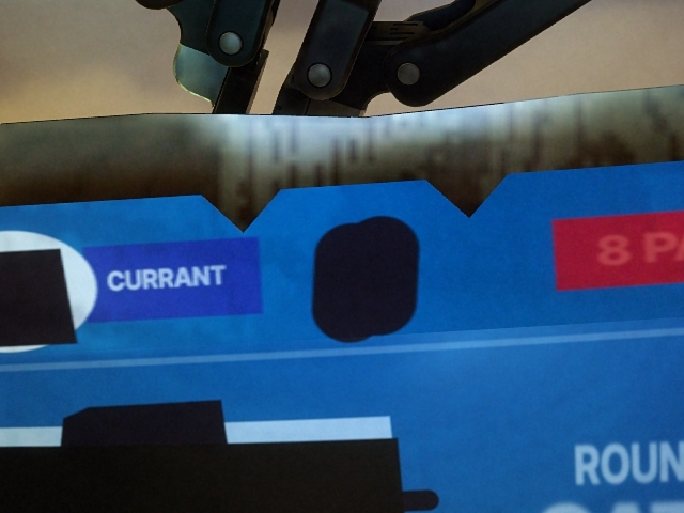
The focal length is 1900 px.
Query: What distance separates the point at x=379, y=200 from the camera?
Result: 12.7 inches
Query: Tell me the distance from the viewpoint to the point at x=633, y=78.
Result: 74.7 inches
Query: what's the real distance the point at x=253, y=493 to the point at x=4, y=336
Result: 2.0 inches
